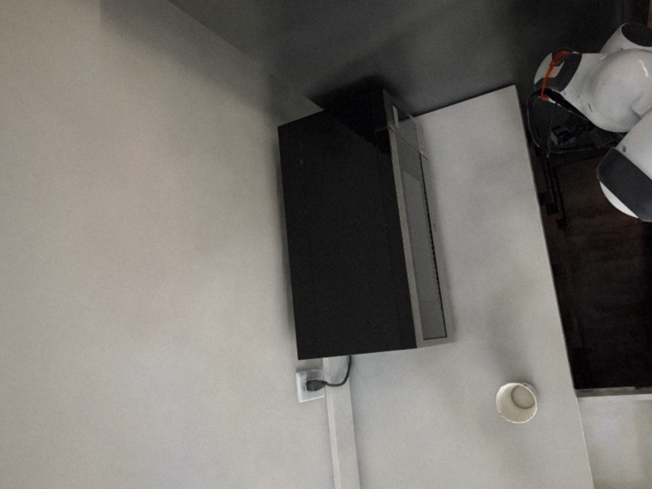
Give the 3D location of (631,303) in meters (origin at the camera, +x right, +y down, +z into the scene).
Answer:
(1.151, 0.223, 1.852)

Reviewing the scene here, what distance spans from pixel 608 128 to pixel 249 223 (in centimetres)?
81.0

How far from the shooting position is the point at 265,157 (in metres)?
1.350

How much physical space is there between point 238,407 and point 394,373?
489 mm

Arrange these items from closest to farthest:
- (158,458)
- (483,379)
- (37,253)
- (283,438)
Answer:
(37,253), (158,458), (283,438), (483,379)

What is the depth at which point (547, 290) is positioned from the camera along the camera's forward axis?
121.6cm

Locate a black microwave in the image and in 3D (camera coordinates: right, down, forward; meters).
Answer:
(342, 196), at (0.041, -0.114, 1.200)

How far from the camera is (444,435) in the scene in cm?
130.1

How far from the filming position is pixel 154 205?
39.00 inches

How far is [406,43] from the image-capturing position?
1.106 metres

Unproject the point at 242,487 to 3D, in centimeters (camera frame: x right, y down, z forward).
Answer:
(-17.1, 50.1, 104.7)

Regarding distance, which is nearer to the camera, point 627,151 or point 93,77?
point 627,151

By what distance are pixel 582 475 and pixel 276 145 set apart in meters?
1.117

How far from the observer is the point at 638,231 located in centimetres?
187.0

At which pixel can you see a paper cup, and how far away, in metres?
(523, 402), 1.196 metres

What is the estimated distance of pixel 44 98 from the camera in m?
0.836

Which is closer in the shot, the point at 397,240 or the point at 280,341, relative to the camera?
the point at 397,240

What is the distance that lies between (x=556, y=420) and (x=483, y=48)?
89.1 cm

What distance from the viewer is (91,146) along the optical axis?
0.894 metres
